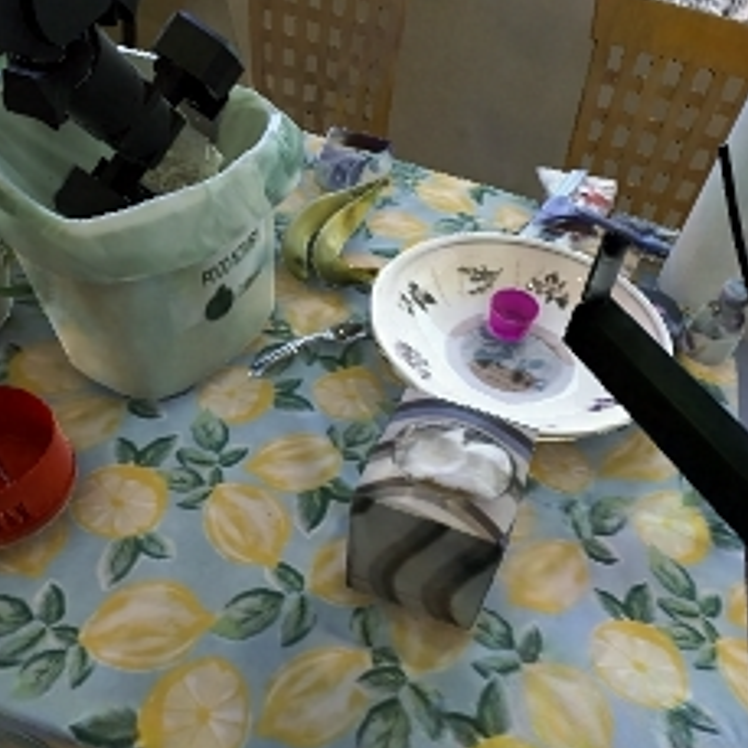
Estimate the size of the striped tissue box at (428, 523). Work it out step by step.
Physical size ~ 17.1 cm
Endpoints: (401, 607), (468, 405)
Size in the image = sqrt((468 - 401)**2 + (607 - 405)**2) = 213 px
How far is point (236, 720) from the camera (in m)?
0.439
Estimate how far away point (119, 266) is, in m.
0.463
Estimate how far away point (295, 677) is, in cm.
46.4
